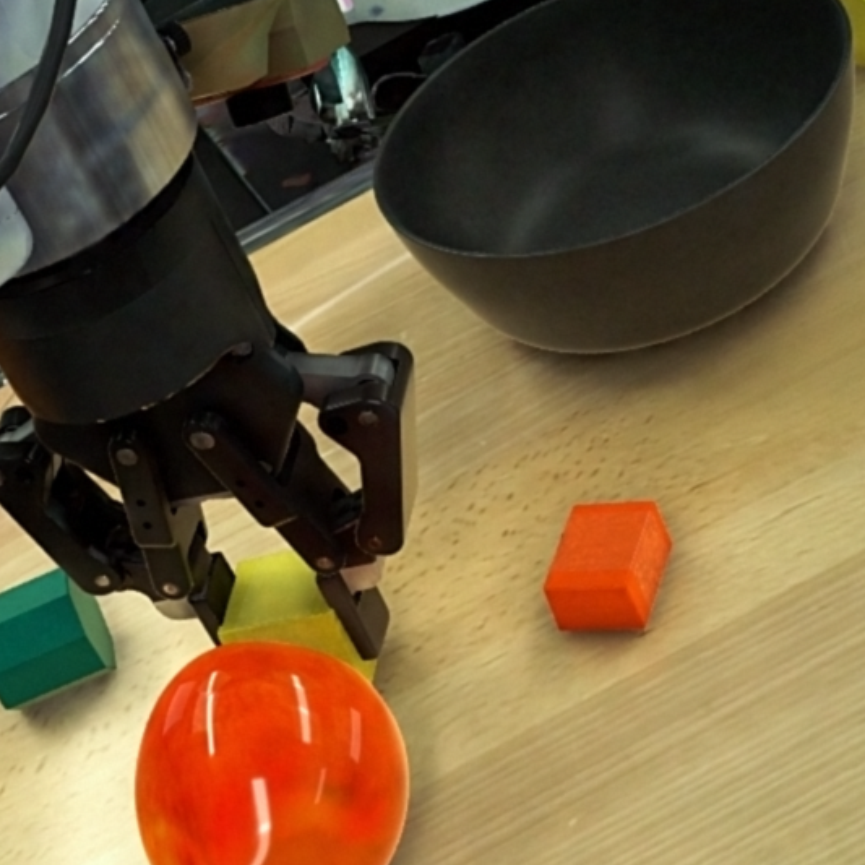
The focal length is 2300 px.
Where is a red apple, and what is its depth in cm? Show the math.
Position in the image: (268, 828)
Edge pixels: (136, 766), (398, 839)
Apparent span = √((398 - 136)² + (839 - 766)²) = 272 px
Actual span ≈ 7.5 cm
Distance from the camera = focal length · actual span / apparent span = 2300 · 7.5 / 272 = 63.4 cm
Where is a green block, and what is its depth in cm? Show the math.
Position in the image: (57, 654)
Edge pixels: (17, 585), (62, 691)
Apparent span = √((62 - 17)² + (691 - 585)²) = 115 px
Actual span ≈ 3.8 cm
Distance from the camera = focal length · actual span / apparent span = 2300 · 3.8 / 115 = 76.0 cm
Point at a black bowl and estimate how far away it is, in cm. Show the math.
Position in the image: (695, 187)
Edge pixels: (373, 173), (843, 173)
Apparent span = 843 - 373 = 470 px
Actual span ≈ 16.6 cm
Distance from the camera = focal length · actual span / apparent span = 2300 · 16.6 / 470 = 81.2 cm
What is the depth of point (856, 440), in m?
0.715
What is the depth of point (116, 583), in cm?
69.8
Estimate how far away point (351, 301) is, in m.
0.880
